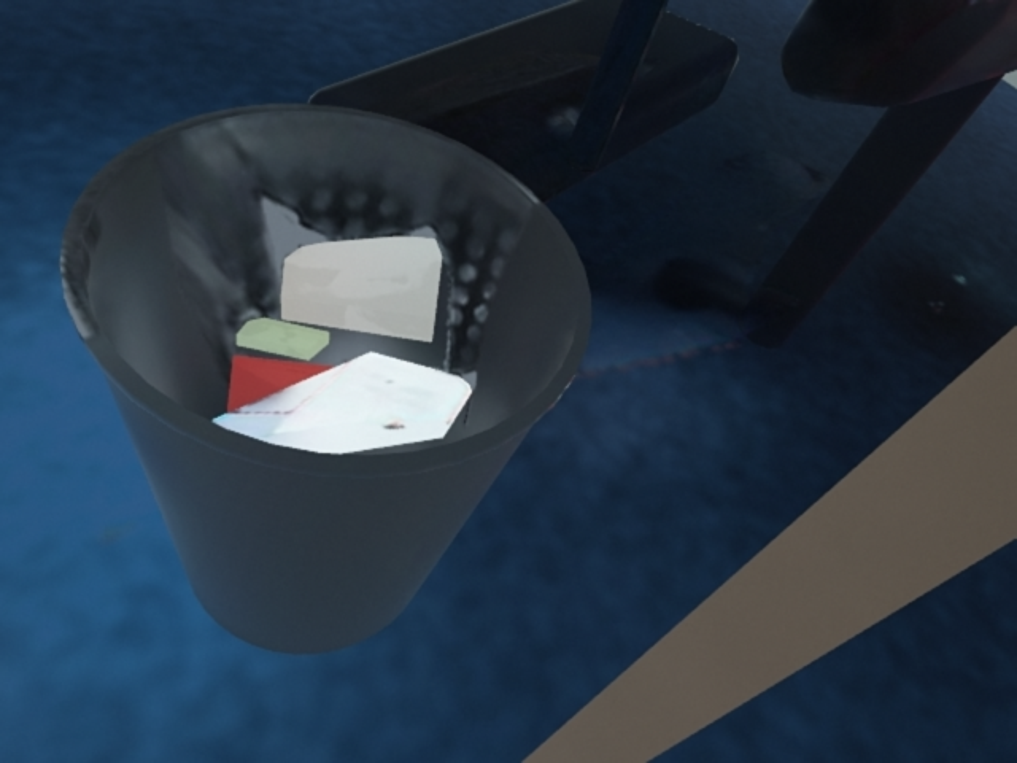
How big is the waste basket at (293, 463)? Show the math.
True size ≈ 25.5 cm
Edge pixels: (244, 106), (443, 552)
Size in the image = √((443 - 244)² + (552 - 106)²) = 488 px
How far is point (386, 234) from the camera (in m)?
0.468
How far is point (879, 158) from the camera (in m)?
0.648
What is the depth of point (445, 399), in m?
0.482
